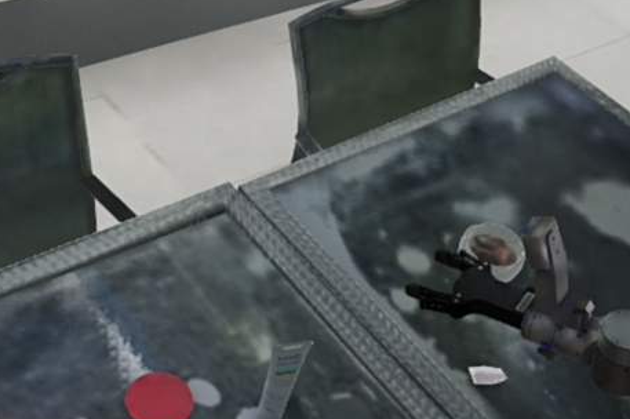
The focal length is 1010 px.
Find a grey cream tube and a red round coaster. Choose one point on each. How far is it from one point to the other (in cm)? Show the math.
Grey cream tube: at (272, 399), depth ~ 128.5 cm
Red round coaster: at (159, 389), depth ~ 133.8 cm
Offset in the image plane ~ 15.0 cm
Depth offset = 133.8 - 128.5 = 5.3 cm
Total distance = sqrt(offset in the image plane**2 + depth offset**2) = sqrt(15.0**2 + 5.3**2) = 15.9 cm
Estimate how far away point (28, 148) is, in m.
1.621
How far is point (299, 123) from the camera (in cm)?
185.7
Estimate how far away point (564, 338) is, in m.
1.184
